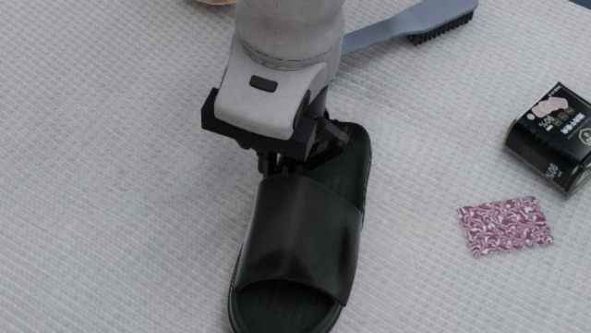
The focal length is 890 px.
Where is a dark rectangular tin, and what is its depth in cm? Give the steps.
Location: (549, 131)
Endpoints: (536, 169), (588, 101)
Size in pixels = √((588 − 536)² + (169 − 101)²) = 86 px
Actual size ≈ 9.4 cm
Depth = focal length × actual size / size in pixels = 890 × 9.4 / 86 = 97.3 cm
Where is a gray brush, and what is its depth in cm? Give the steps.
Location: (410, 24)
Endpoints: (401, 11), (416, 46)
Size in pixels = √((416 − 401)² + (46 − 11)²) = 38 px
Actual size ≈ 4.4 cm
Depth = focal length × actual size / size in pixels = 890 × 4.4 / 38 = 103.1 cm
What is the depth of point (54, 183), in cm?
91.7
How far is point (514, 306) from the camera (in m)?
0.868
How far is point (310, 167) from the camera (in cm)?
84.0
